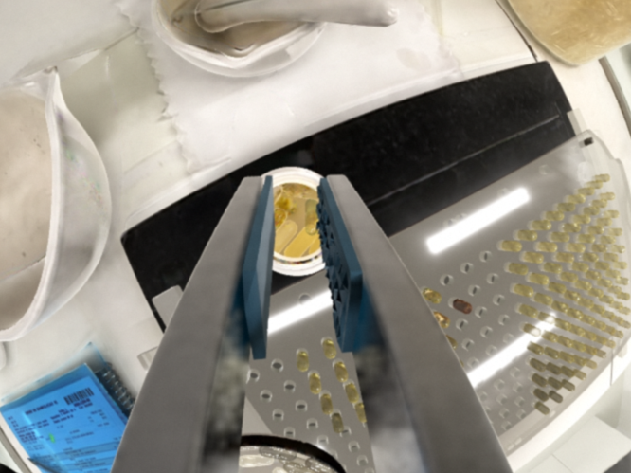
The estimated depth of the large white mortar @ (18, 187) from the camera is 6.7 in.
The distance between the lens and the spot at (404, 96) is 8.4 in.
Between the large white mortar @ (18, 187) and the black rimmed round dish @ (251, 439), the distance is 10.7 in.
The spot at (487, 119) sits 7.9 in from the camera.
